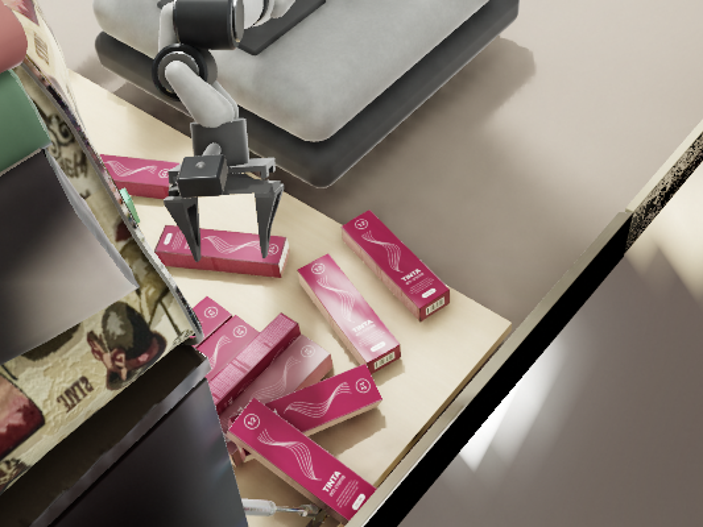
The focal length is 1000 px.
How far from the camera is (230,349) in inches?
47.77

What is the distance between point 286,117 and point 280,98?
2.7 centimetres

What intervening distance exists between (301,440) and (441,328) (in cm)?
25.0

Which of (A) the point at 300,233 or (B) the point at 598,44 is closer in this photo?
(A) the point at 300,233

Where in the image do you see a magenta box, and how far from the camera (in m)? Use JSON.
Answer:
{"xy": [286, 333], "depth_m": 1.197}

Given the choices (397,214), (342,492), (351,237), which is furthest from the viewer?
(397,214)

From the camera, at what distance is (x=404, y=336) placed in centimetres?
123.9

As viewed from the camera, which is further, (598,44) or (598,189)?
(598,44)

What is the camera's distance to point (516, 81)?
5.190 feet

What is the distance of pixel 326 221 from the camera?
1367mm

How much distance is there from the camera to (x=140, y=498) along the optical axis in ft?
2.36

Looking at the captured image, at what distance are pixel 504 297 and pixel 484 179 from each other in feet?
0.71

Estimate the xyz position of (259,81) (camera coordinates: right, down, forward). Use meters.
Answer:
(-0.123, -0.244, 1.333)

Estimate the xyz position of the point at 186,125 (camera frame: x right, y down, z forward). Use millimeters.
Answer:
(-260, -217, 1569)

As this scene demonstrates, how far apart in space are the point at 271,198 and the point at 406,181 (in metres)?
0.48

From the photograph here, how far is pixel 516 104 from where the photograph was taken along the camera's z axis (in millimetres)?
1547

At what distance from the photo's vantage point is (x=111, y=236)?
598 millimetres

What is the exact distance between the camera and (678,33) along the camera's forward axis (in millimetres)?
1628

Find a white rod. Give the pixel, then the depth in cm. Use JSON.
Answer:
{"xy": [264, 509], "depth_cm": 96.7}
